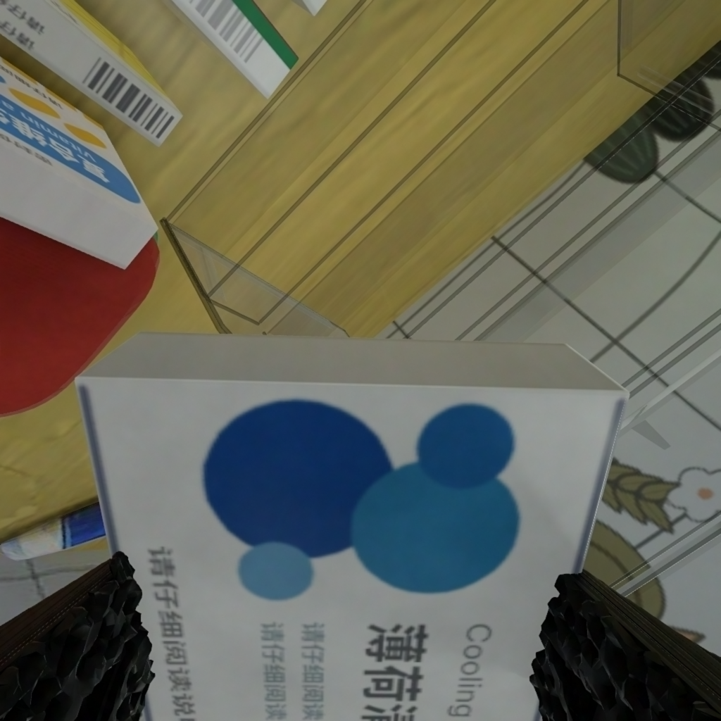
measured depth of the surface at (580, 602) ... 7.1 cm
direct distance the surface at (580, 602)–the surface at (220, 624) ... 5.8 cm
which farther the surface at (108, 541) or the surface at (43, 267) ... the surface at (43, 267)
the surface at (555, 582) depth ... 7.7 cm
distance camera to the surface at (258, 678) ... 8.4 cm
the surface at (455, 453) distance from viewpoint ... 6.8 cm
